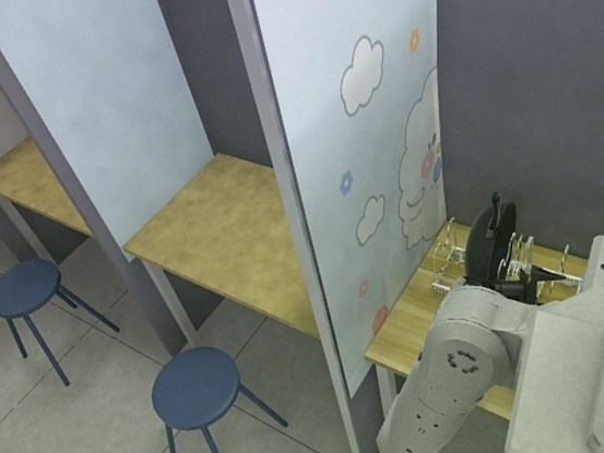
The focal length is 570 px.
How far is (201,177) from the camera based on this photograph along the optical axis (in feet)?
7.91

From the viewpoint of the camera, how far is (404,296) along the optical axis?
179.5cm

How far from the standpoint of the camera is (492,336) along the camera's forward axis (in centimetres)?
76.7

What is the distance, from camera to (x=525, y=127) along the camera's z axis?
1531 millimetres

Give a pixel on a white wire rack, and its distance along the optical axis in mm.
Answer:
(526, 266), 1739 mm

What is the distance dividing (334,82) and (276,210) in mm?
1104

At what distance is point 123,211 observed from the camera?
2170mm

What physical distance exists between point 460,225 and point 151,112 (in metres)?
1.20

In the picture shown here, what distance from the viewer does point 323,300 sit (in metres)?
1.36

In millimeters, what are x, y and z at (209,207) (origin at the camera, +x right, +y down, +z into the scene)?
(-368, -72, 2263)

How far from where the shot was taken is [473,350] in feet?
2.55

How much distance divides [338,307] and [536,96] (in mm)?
733

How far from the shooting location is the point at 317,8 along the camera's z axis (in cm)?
99.5

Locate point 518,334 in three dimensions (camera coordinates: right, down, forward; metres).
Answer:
(0.288, 0.145, 0.757)

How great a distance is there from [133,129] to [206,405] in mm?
1024

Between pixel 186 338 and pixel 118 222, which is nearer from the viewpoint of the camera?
pixel 118 222

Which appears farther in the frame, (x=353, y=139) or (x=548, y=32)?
(x=548, y=32)

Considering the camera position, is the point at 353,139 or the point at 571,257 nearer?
the point at 353,139
